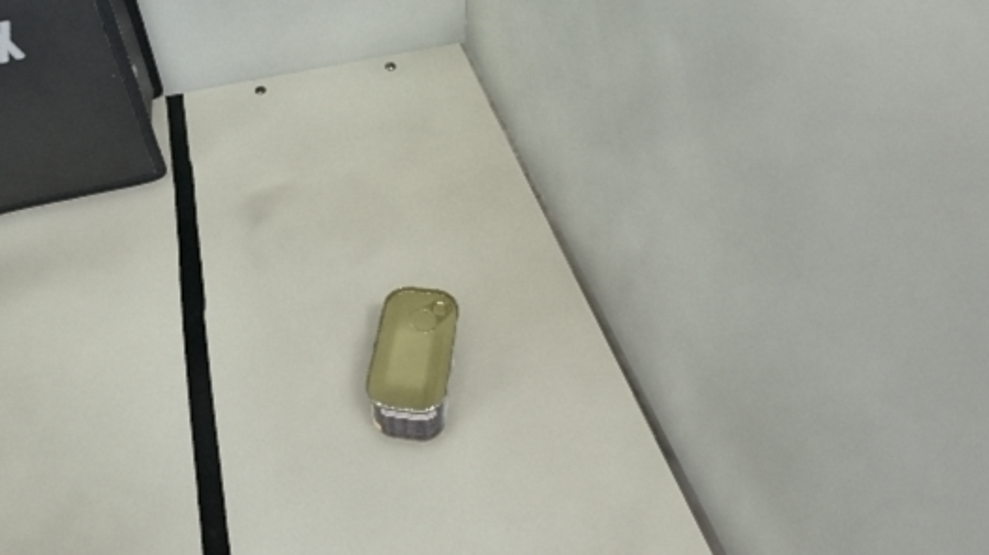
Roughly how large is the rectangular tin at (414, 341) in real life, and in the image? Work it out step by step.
Actual span ≈ 10.8 cm
Edge pixels: (400, 438), (422, 287)
Span in pixels = sqrt((422 - 400)^2 + (438 - 287)^2) = 153 px
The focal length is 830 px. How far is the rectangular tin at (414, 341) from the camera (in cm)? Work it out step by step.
Distance = focal length * actual span / span in pixels = 830 * 10.8 / 153 = 58.6 cm
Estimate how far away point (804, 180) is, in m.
0.37
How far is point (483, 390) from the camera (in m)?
0.61
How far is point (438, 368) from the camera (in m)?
0.57
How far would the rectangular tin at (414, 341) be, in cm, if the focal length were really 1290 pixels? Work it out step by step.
Distance = focal length * actual span / span in pixels = 1290 * 10.8 / 153 = 91.1 cm
